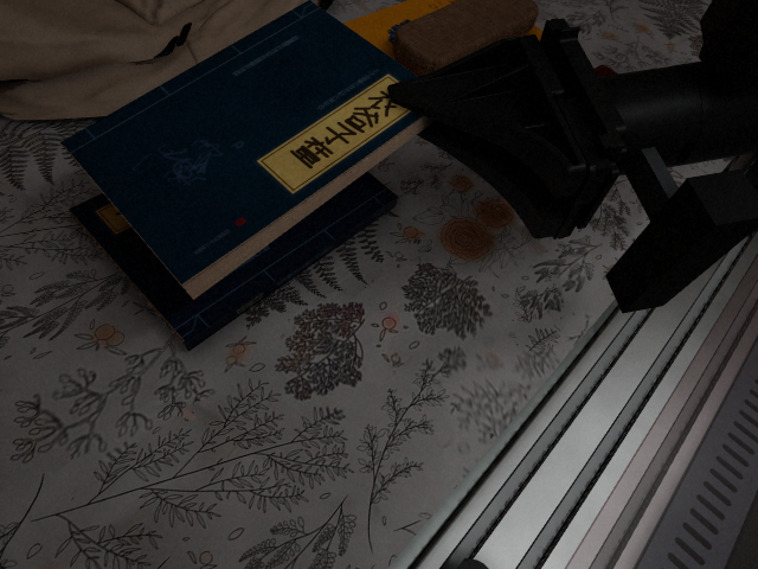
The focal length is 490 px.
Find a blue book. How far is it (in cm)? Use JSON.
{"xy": [211, 172], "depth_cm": 26.7}
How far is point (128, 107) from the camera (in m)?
0.292
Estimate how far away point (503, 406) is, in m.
0.308
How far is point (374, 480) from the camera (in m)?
0.273
